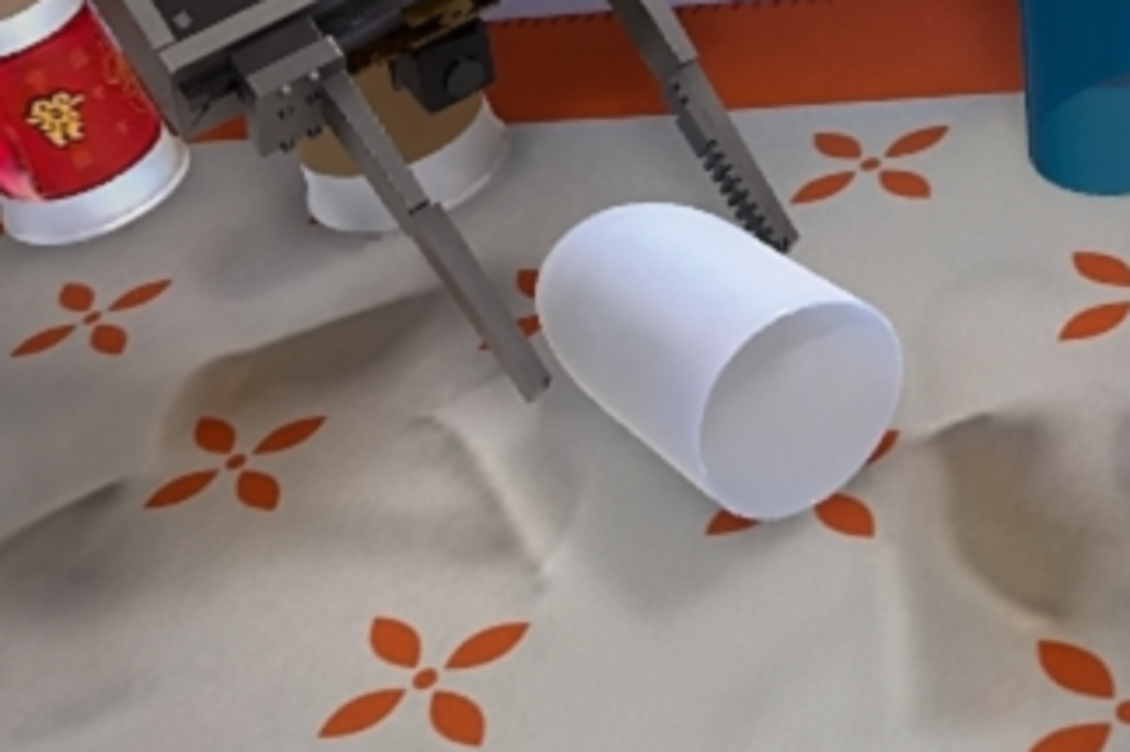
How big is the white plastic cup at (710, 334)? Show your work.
Actual span ≈ 10.1 cm
Opposite edges: (577, 224), (864, 461)
Apparent span = √((864 − 577)² + (461 − 224)²) = 372 px
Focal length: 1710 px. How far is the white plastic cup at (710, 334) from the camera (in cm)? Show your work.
Depth = focal length × actual span ÷ apparent span = 1710 × 10.1 ÷ 372 = 46.4 cm
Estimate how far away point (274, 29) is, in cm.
42.5
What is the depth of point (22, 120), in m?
0.600
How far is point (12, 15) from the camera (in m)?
0.597
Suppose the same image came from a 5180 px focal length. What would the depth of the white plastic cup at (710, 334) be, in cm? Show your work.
Depth = focal length × actual span ÷ apparent span = 5180 × 10.1 ÷ 372 = 140.6 cm
